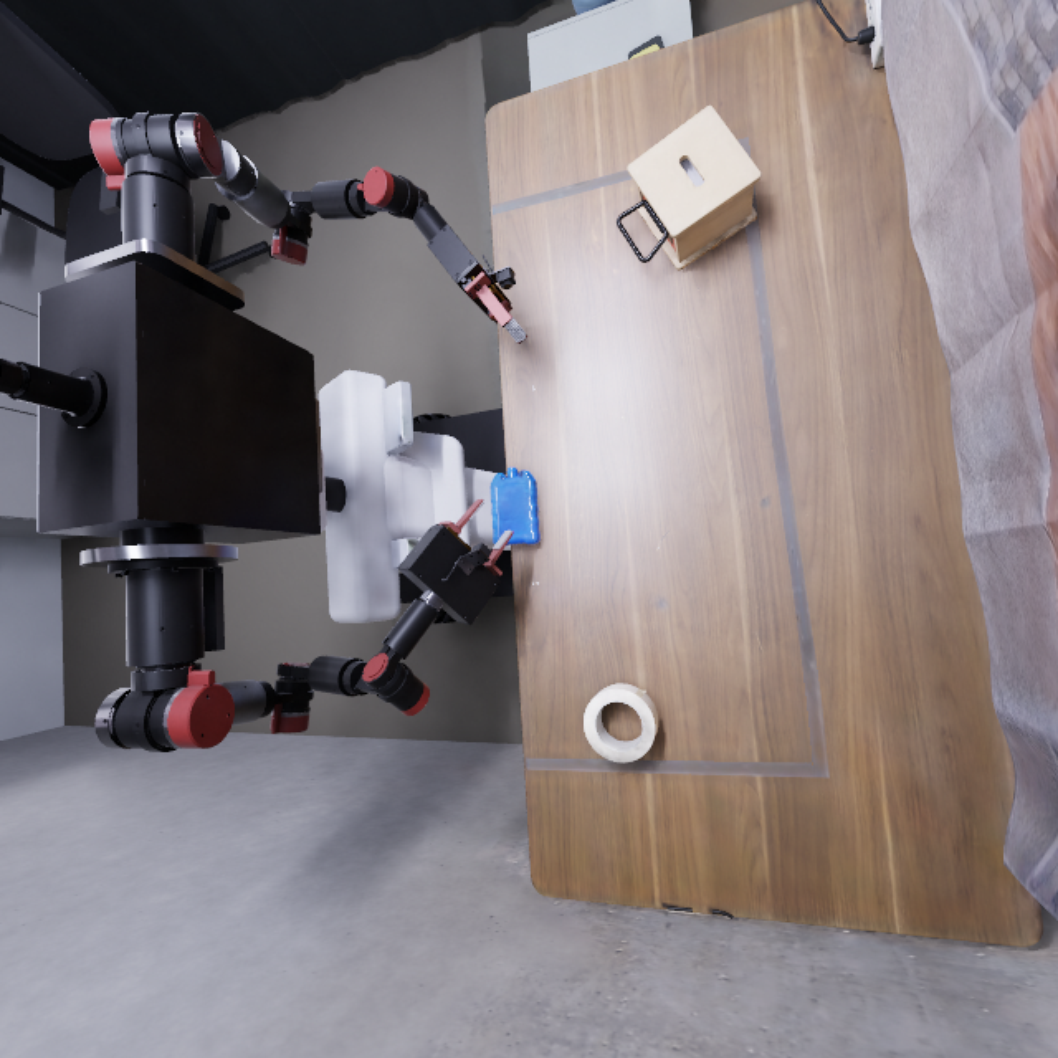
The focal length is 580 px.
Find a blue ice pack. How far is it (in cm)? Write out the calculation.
Location: (516, 496)
Endpoints: (512, 468), (516, 543)
Apparent span = sqrt((516 - 512)^2 + (543 - 468)^2) = 75 px
Actual span ≈ 13.8 cm
Depth = focal length * actual span / apparent span = 580 * 13.8 / 75 = 106.7 cm
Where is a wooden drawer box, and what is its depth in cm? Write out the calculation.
Location: (710, 152)
Endpoints: (663, 140), (729, 236)
Apparent span = sqrt((729 - 663)^2 + (236 - 140)^2) = 116 px
Actual span ≈ 18.4 cm
Depth = focal length * actual span / apparent span = 580 * 18.4 / 116 = 92.0 cm
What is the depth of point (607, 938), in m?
0.88
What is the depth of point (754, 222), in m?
0.97
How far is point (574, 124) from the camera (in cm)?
108.3
